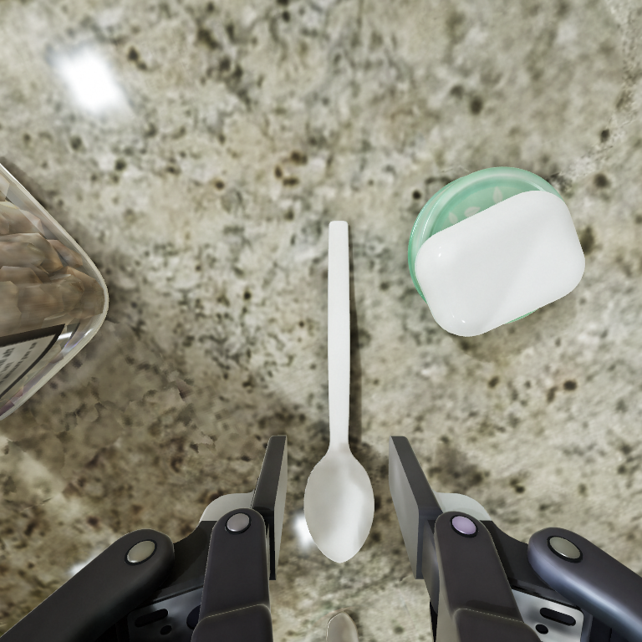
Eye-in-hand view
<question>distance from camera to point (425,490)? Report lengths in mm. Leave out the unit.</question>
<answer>83</answer>
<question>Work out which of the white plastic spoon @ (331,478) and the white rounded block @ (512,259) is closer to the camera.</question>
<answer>white rounded block</answer>
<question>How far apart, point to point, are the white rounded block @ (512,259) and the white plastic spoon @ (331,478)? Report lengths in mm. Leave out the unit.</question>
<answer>136</answer>
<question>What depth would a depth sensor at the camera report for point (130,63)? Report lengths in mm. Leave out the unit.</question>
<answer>134</answer>
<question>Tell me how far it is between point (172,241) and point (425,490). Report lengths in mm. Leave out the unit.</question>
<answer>147</answer>
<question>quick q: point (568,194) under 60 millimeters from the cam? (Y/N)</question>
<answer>N.</answer>
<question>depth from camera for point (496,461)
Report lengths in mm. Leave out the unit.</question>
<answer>166</answer>
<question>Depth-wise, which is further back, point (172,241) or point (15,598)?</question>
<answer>point (15,598)</answer>
